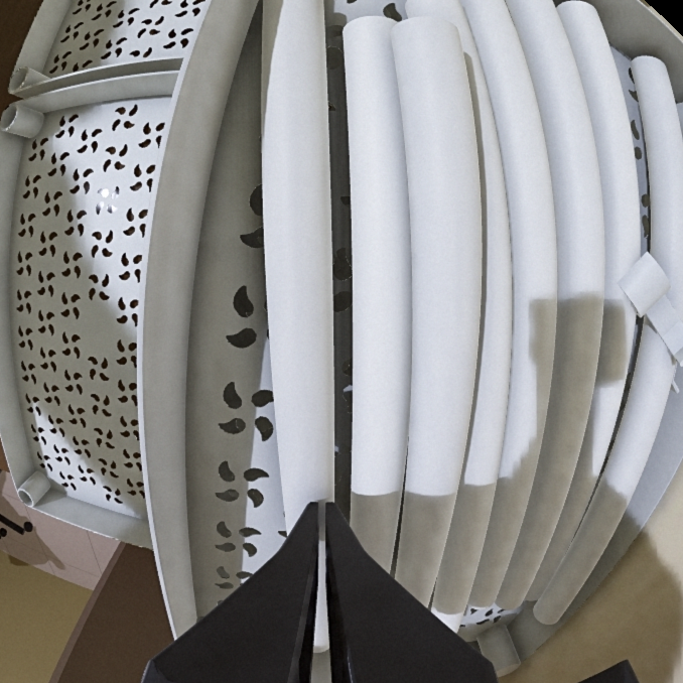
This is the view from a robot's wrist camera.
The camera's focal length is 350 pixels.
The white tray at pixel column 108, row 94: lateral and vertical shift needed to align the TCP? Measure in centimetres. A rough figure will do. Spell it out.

left: fourteen centimetres, then up: twenty centimetres

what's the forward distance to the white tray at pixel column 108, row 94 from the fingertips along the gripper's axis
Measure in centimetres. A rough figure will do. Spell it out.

eleven centimetres

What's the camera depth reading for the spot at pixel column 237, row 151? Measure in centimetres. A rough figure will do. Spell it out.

eight centimetres

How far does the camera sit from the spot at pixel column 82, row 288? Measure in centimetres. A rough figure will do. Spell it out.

nineteen centimetres

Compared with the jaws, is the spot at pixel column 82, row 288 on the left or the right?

left

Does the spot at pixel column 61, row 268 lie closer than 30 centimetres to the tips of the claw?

yes

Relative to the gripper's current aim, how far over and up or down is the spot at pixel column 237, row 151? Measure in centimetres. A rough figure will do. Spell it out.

left: two centimetres, then up: eleven centimetres

